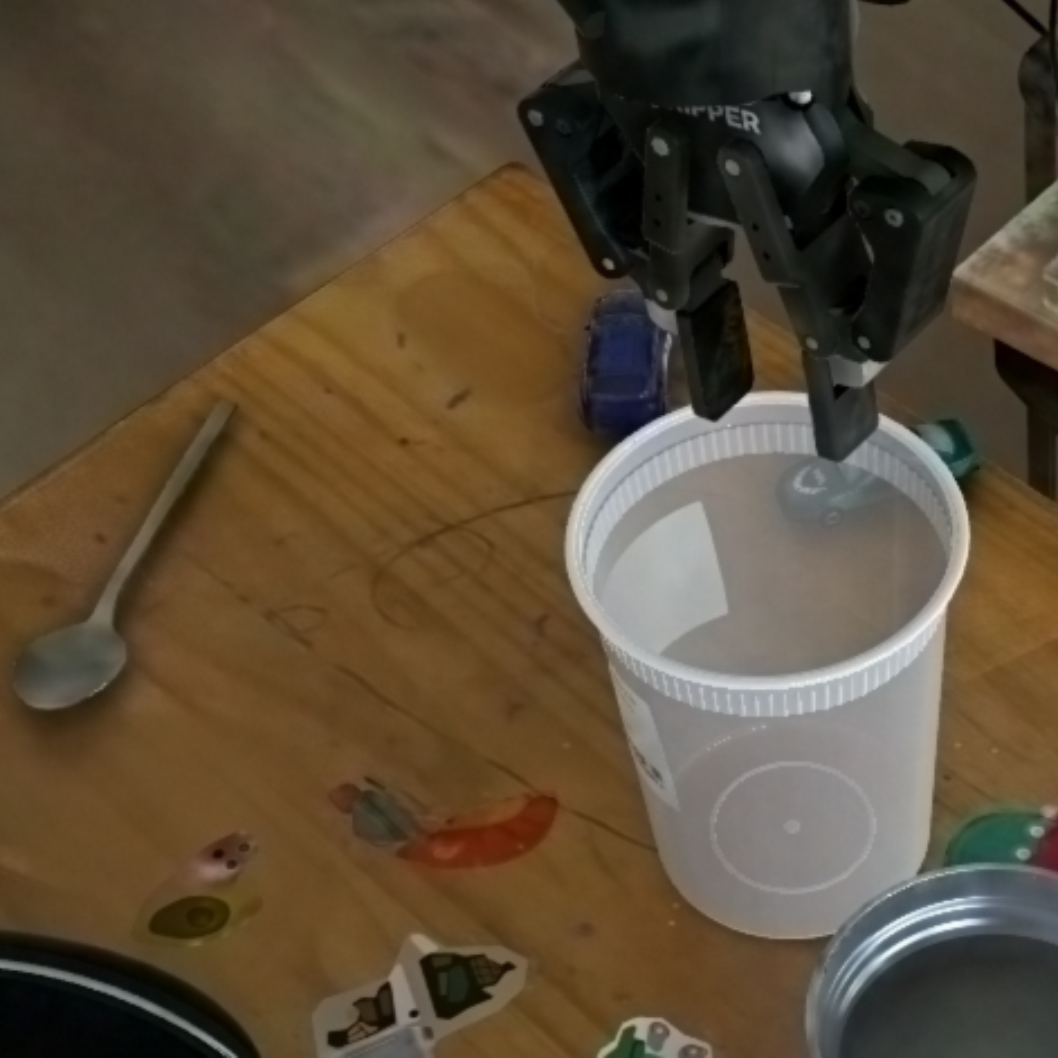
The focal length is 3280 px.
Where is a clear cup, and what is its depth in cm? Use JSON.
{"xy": [782, 794], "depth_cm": 95.1}
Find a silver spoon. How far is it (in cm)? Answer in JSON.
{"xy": [70, 672], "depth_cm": 112.5}
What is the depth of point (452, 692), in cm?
110.1
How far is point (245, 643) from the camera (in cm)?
113.0
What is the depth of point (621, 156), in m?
0.930
